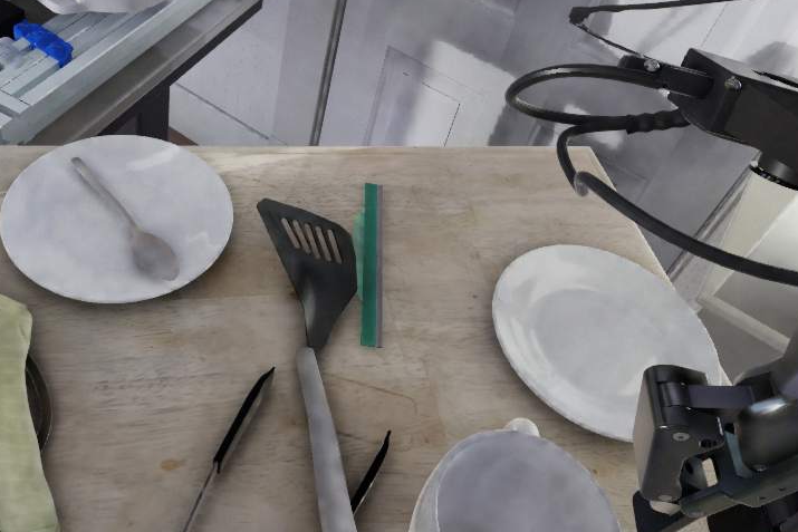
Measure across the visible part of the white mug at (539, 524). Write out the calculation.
Actual size ≈ 9.8 cm
Endpoints: (410, 524), (619, 524)
Apparent size = 619 - 410 = 209 px
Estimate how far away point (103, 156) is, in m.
0.608
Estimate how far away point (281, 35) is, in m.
1.619
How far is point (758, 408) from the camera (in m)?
0.250
